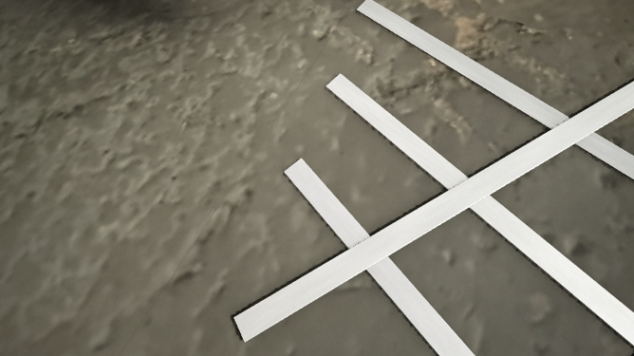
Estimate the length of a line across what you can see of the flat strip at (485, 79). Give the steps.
Real size ≈ 15.7 cm
Edges: (361, 4), (560, 124)
Apparent size = √((560 - 361)² + (124 - 4)²) = 232 px
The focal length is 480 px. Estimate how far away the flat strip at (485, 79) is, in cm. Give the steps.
Distance from the camera = focal length · real size / apparent size = 480 · 15.7 / 232 = 32.5 cm
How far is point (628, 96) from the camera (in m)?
0.304
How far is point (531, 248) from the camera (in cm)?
27.0
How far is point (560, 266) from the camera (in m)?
0.264
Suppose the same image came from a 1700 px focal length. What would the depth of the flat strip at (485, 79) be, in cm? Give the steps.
Distance from the camera = focal length · real size / apparent size = 1700 · 15.7 / 232 = 115.0 cm
